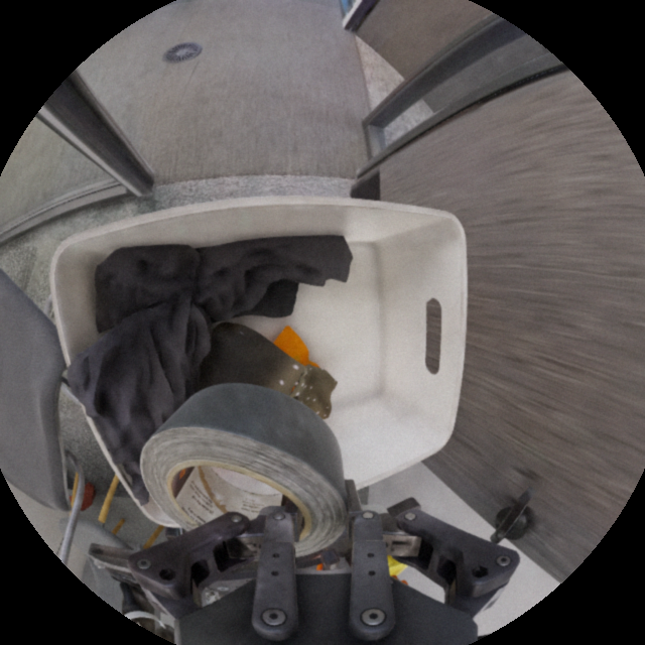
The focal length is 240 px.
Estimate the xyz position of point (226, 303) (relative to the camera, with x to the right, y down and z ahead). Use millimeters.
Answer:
(-101, -20, 242)

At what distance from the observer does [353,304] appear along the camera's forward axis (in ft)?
1.218

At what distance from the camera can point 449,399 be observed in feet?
0.879

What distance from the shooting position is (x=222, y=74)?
2.231ft

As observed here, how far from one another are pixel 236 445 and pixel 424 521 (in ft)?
0.285

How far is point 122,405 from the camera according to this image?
0.491 feet

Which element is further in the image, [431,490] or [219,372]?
[431,490]

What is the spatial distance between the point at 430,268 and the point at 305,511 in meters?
0.276

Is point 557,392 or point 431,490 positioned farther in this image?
point 431,490

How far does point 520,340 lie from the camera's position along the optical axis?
1.124 feet

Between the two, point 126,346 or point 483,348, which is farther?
point 483,348

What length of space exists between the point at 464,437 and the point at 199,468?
0.554 m

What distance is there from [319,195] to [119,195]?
0.870 metres

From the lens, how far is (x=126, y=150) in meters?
0.442

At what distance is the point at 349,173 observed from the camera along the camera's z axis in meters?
0.989

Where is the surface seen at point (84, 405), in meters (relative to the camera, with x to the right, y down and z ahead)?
(-0.190, 0.066, 0.120)

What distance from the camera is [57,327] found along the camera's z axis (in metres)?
0.106
